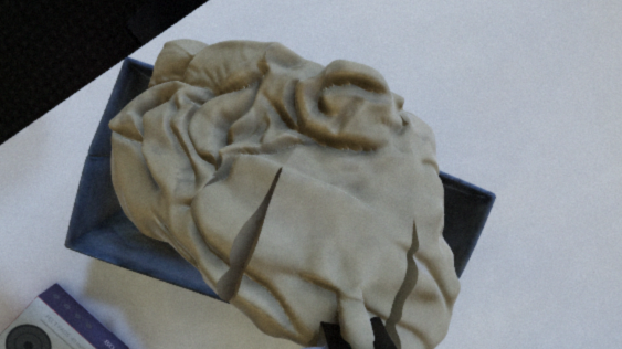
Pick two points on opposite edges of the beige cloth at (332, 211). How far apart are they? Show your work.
Real size ≈ 18.8 cm
Edges: (154, 65), (452, 310)
Size in pixels = √((452 - 154)² + (310 - 65)²) = 386 px
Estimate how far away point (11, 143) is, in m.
0.44
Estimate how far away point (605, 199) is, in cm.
43.4
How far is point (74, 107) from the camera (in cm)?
43.1
